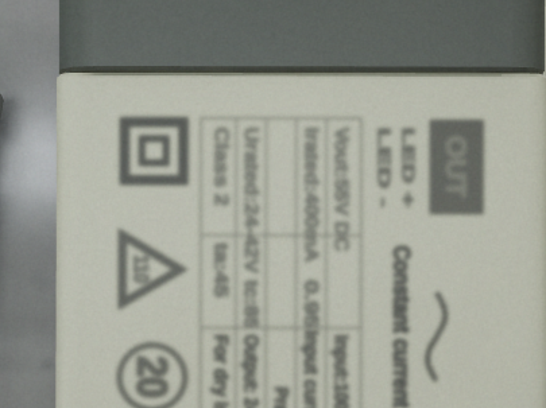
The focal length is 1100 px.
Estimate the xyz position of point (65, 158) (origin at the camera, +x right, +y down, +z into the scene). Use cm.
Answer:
(-1.7, -0.4, 8.8)

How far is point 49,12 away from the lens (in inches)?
7.36

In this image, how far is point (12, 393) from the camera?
0.184 m

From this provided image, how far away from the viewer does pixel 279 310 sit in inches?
3.46

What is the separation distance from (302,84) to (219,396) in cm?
2.6

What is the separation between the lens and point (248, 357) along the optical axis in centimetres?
8.8

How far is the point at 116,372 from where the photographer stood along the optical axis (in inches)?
3.43

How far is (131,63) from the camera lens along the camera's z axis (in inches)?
3.47

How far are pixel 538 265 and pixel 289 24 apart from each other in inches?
1.09

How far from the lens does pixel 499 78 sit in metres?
0.090

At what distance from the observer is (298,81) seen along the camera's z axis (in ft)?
0.292

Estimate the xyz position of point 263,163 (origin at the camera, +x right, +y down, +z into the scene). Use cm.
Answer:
(-0.1, -0.3, 8.9)

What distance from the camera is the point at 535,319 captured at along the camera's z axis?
8.9 centimetres

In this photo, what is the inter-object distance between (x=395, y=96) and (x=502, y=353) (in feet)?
0.073

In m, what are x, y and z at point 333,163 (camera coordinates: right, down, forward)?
(0.005, -0.003, 0.089)
